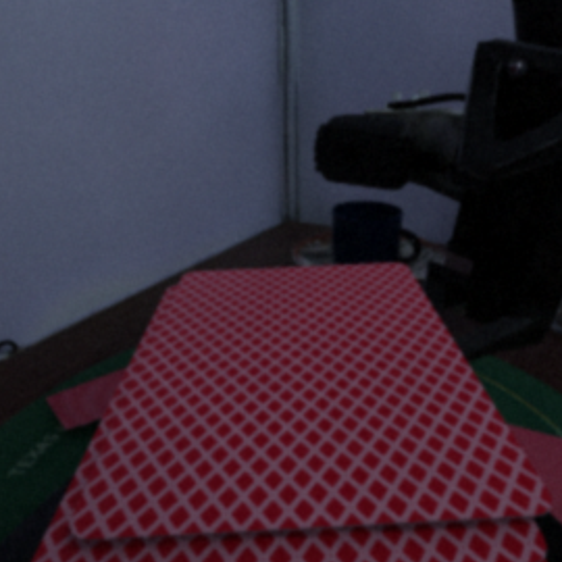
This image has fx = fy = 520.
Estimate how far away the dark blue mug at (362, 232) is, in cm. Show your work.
Real size ≈ 9.8 cm
Edges: (330, 232), (412, 232)
Apparent size = 412 - 330 = 82 px
Depth = focal length * real size / apparent size = 520 * 9.8 / 82 = 62.1 cm
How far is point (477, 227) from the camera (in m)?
0.287
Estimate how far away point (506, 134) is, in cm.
24.5
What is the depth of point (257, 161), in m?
0.898
